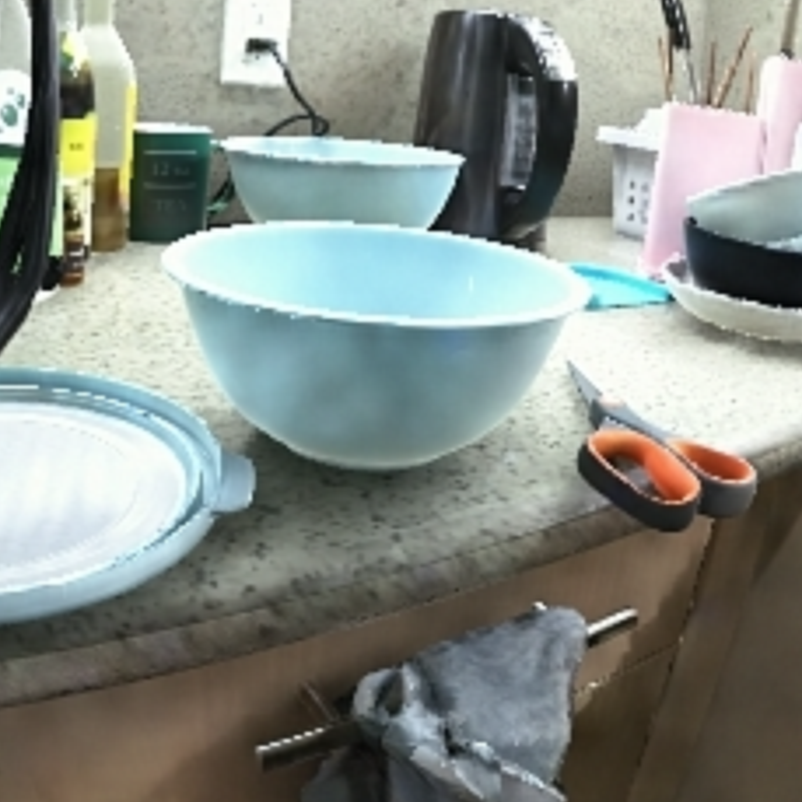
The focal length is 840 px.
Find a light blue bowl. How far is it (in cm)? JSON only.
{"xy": [295, 344], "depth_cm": 29.3}
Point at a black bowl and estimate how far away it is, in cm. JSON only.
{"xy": [705, 246], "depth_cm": 60.0}
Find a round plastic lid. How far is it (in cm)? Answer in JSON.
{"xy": [36, 523], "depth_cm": 27.4}
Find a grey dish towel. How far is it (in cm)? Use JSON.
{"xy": [474, 709], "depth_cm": 31.2}
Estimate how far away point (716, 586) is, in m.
0.509
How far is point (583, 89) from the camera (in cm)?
108.3
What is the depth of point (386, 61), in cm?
91.8
